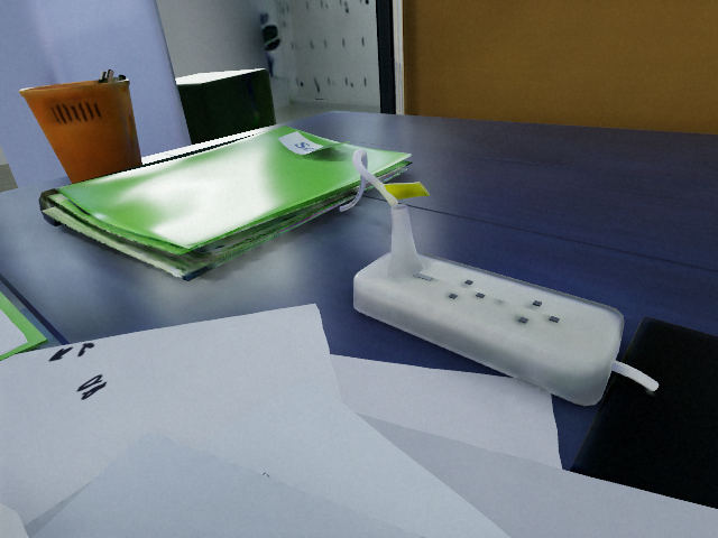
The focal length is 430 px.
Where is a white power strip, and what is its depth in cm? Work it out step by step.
Position in the image: (490, 327)
Edge pixels: (369, 265), (652, 379)
Size in the image = √((652 − 369)² + (379 − 265)²) = 305 px
Actual size ≈ 15.9 cm
Depth = focal length × actual size / size in the image = 430 × 15.9 / 305 = 22.4 cm
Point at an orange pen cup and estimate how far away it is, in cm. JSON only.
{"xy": [73, 131], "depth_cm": 50.2}
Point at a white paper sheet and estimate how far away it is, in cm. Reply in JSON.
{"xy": [352, 465], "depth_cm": 17.3}
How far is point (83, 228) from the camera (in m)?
0.400
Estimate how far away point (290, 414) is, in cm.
20.0
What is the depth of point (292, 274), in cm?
32.1
